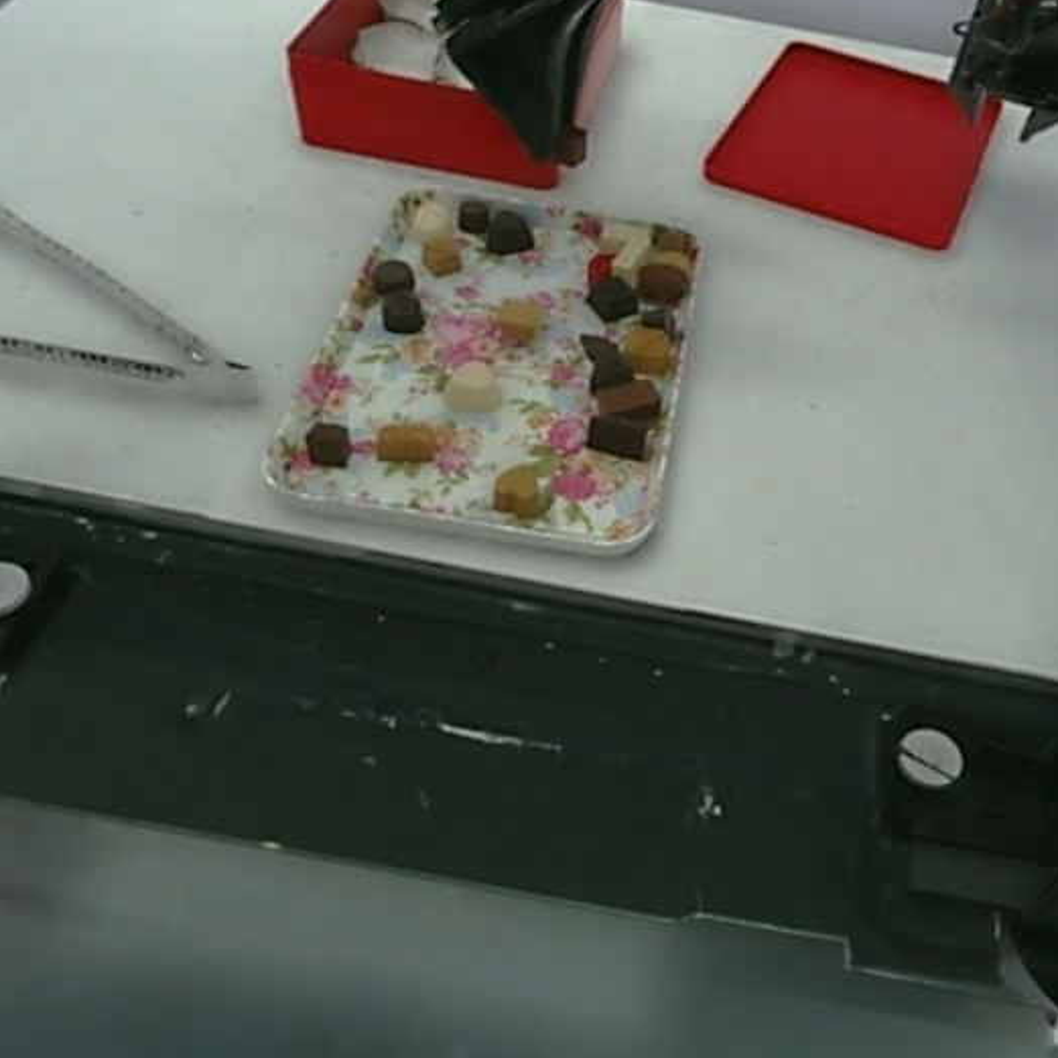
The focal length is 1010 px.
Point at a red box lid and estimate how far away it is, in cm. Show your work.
Position in the image: (898, 137)
Endpoints: (741, 105), (976, 177)
Size in the image = sqrt((976 - 741)**2 + (177 - 105)**2) = 246 px
Real size ~ 20.5 cm
Depth = focal length * real size / size in the image = 1010 * 20.5 / 246 = 84.2 cm
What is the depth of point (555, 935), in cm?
42.4
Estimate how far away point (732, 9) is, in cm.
96.6
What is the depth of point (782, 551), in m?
0.56
